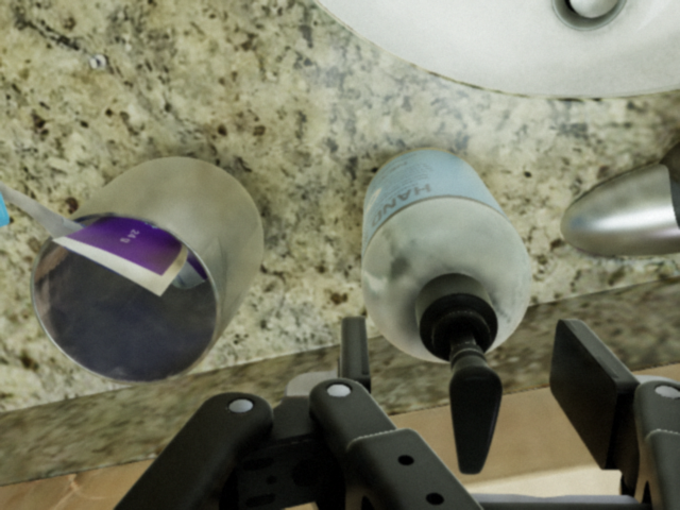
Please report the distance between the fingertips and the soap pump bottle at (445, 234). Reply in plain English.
From the fingertips, the distance to the soap pump bottle at (445, 234) comes to 5.5 centimetres.
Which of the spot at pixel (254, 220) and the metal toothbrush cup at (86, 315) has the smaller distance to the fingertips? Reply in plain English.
Of the spot at pixel (254, 220) and the metal toothbrush cup at (86, 315), the one closer to the gripper's fingertips is the spot at pixel (254, 220).
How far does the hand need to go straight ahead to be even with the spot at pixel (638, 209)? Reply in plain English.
Only counting the approach direction, the spot at pixel (638, 209) is forward of the fingertip plane by 15.3 centimetres.
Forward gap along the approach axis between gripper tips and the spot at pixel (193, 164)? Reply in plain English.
The forward offset of the spot at pixel (193, 164) from the gripper's fingertips along the gripper's axis is 14.0 centimetres.
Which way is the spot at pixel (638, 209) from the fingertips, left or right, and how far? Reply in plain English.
With respect to the gripper tips, the lateral displacement of the spot at pixel (638, 209) is 12.2 centimetres right.
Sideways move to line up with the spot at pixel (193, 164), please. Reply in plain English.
The TCP must translate sideways to align with the spot at pixel (193, 164), by 10.5 centimetres left.
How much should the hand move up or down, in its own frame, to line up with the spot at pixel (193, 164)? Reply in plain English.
The up/down offset of the spot at pixel (193, 164) from the tool axis, in the gripper's frame, is 2.9 centimetres up.
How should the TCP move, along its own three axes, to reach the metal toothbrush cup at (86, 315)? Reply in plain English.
In the end effector's own frame, reaching the metal toothbrush cup at (86, 315) takes a move of 15.2 centimetres left, 3.6 centimetres down and 10.5 centimetres forward.
